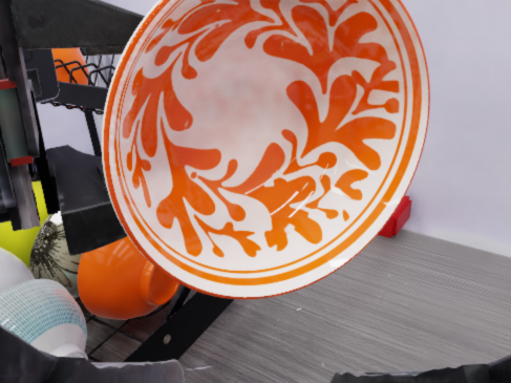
[INFO] fingertips to the orange patterned white bowl at <335, 84> along approach axis: 4.1 inches
[INFO] nearest to tool tip (the spot at <317, 1> vs the spot at <145, 22>): The spot at <145, 22>
[INFO] shift to point the gripper at the orange patterned white bowl at <335, 84>: 1.4 inches to the right, 1.8 inches up
